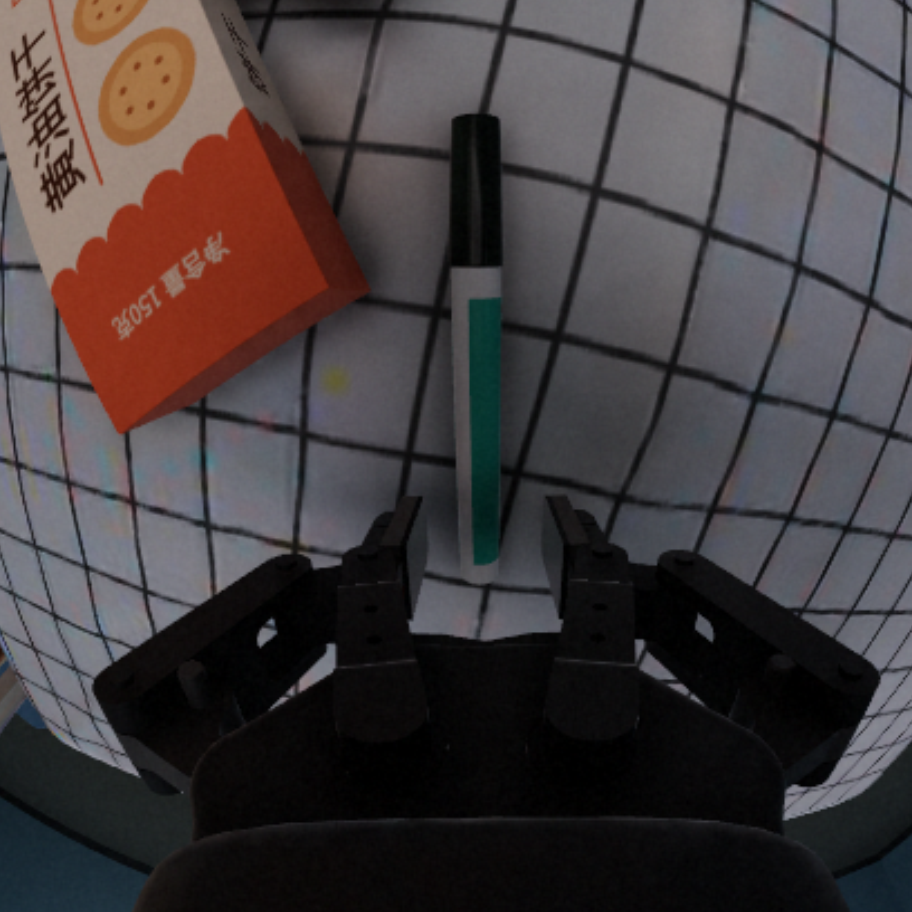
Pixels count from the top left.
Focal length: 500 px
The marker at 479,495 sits 0.01m from the gripper's fingertips.
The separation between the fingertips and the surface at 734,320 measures 0.11m.
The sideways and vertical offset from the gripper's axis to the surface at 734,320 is 0.08m right and 0.07m up.
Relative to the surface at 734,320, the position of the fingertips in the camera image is lower.
